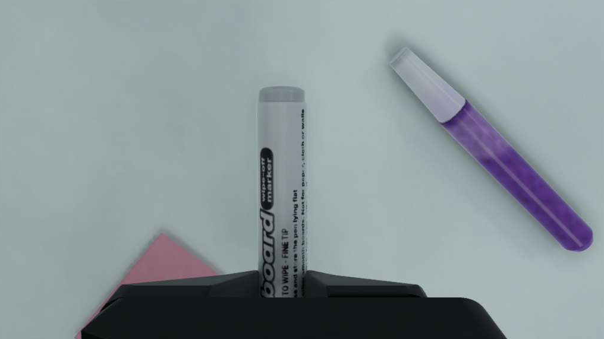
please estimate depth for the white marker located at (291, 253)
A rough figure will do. approximately 0.16 m
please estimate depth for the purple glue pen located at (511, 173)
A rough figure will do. approximately 0.22 m
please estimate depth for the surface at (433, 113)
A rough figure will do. approximately 0.22 m
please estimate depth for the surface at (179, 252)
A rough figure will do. approximately 0.24 m
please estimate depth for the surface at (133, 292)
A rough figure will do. approximately 0.09 m
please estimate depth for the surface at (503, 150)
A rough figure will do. approximately 0.22 m
